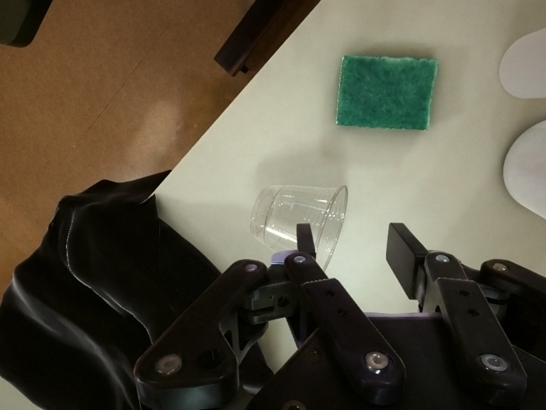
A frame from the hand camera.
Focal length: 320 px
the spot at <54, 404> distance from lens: 44.2 cm.
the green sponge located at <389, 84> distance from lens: 28.3 cm.
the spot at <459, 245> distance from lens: 33.1 cm.
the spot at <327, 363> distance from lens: 8.0 cm.
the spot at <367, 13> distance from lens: 28.8 cm.
